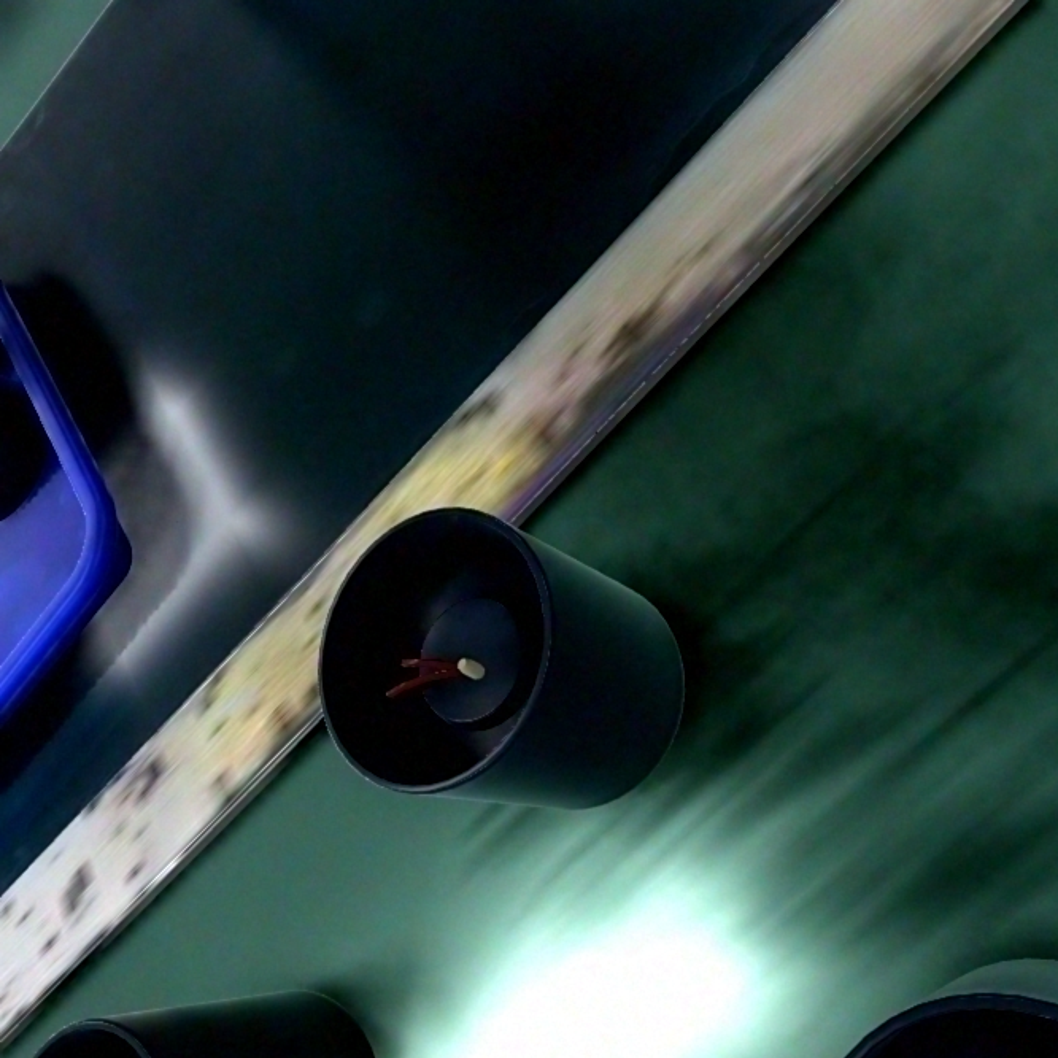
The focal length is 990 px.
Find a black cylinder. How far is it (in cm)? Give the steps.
Pixel: (531, 680)
Edge pixels: (320, 639), (684, 675)
Size in pixels = sqrt((684 - 320)^2 + (675 - 639)^2) = 366 px
Physical size ≈ 8.9 cm
Depth = focal length * physical size / size in pixels = 990 * 8.9 / 366 = 24.1 cm
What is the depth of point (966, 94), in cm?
25.8
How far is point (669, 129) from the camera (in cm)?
29.7
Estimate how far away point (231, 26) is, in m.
0.423
